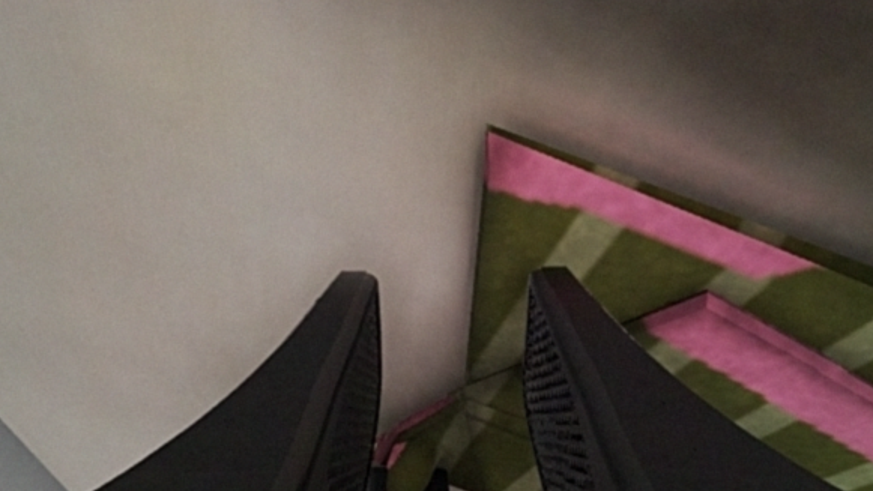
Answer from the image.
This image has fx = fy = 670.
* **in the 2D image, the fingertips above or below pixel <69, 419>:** above
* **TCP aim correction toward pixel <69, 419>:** left 19 centimetres / down 18 centimetres
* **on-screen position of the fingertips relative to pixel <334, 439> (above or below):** above
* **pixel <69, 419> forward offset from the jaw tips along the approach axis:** 16 centimetres
